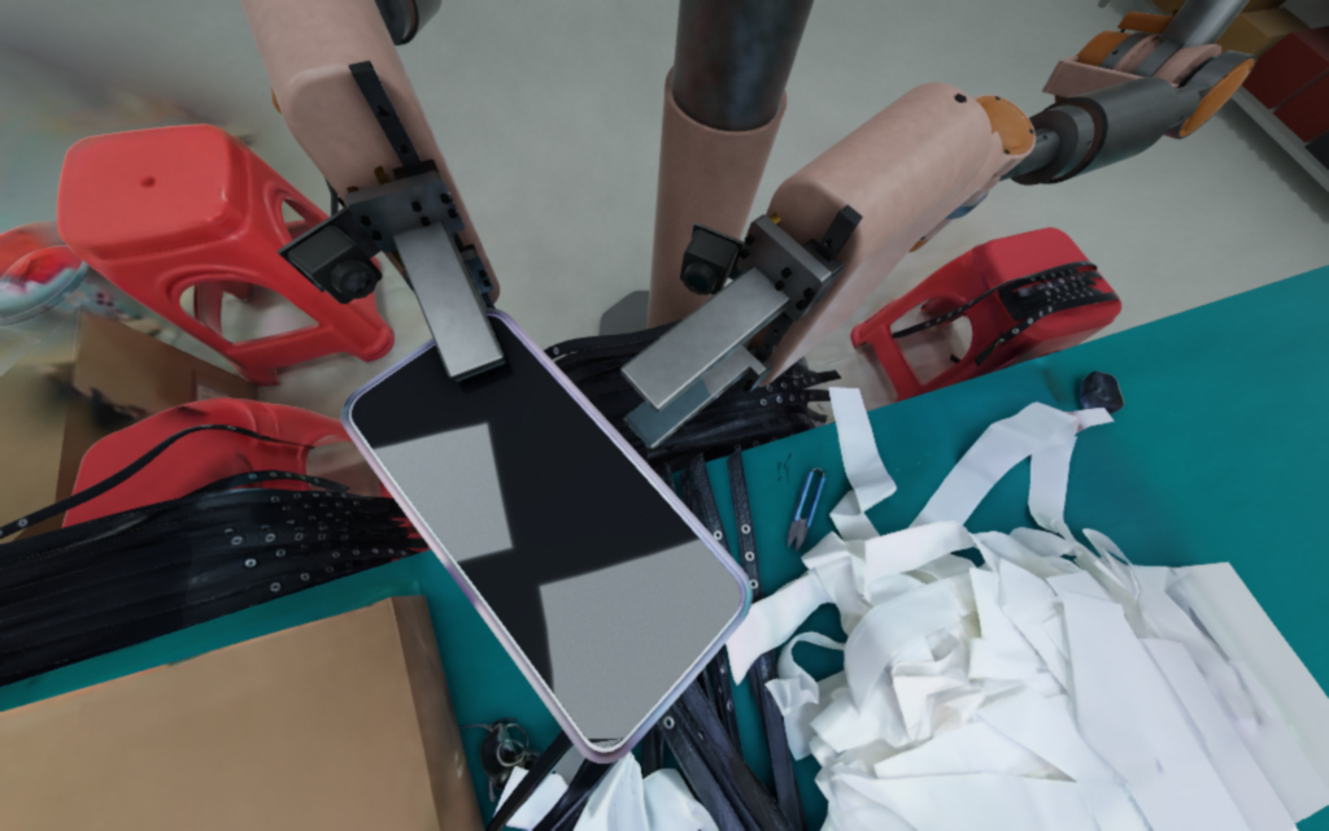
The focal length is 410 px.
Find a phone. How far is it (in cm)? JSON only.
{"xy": [621, 623], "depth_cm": 14.7}
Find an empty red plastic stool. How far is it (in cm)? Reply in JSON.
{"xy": [129, 203], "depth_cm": 81.0}
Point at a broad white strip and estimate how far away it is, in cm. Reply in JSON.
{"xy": [1190, 781], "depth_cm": 32.8}
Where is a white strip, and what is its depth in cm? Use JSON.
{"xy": [855, 427], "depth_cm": 53.9}
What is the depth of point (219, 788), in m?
0.211
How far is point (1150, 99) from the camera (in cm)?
31.6
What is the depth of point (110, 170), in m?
0.826
